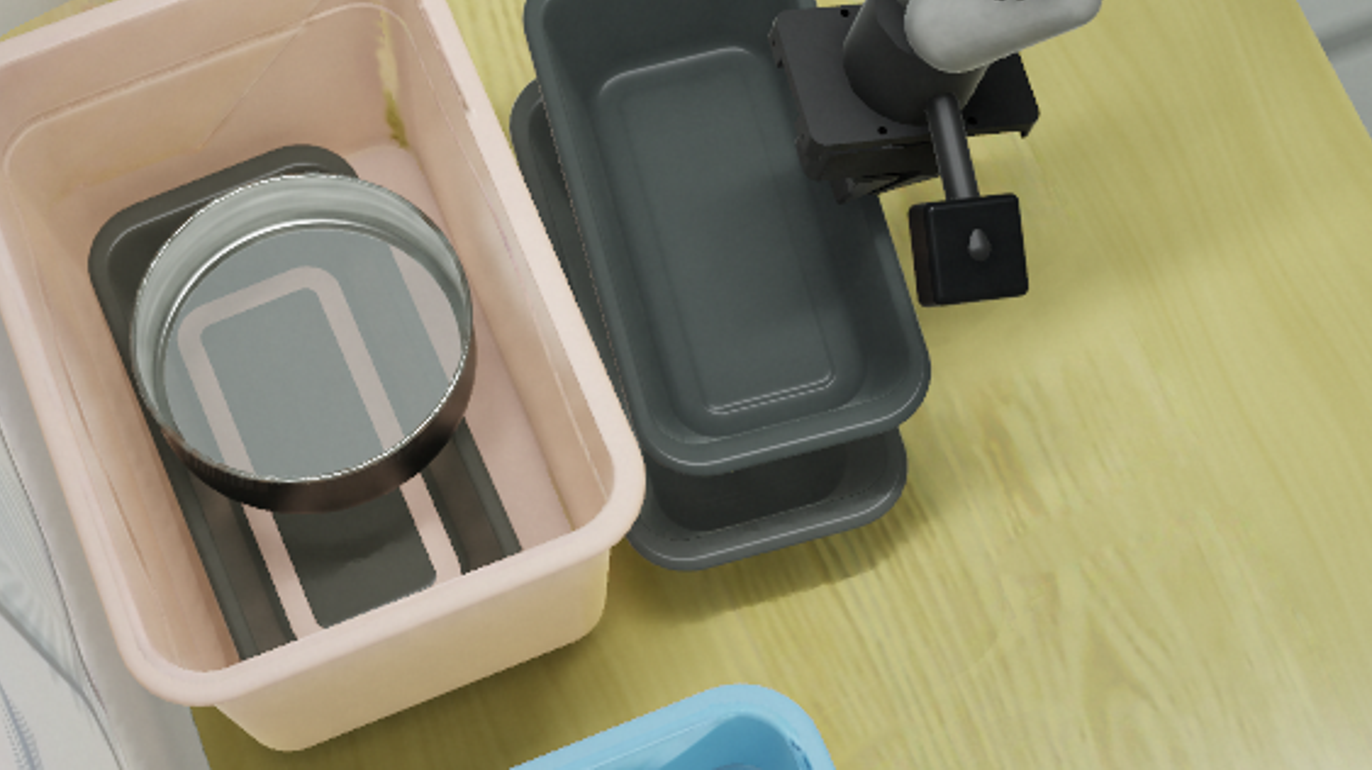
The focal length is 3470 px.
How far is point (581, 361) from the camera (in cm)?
139.6
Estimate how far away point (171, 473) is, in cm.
150.8
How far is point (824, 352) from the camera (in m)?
1.51
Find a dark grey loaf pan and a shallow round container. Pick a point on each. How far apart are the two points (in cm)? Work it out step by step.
Dark grey loaf pan: at (661, 154), depth: about 155.8 cm
Shallow round container: at (274, 313), depth: about 153.6 cm
Offset across the image: about 18.5 cm
Depth offset = 155.8 - 153.6 = 2.2 cm
Straight-line distance = sqrt(offset across the image^2 + depth offset^2) = sqrt(18.5^2 + 2.2^2) = 18.6 cm
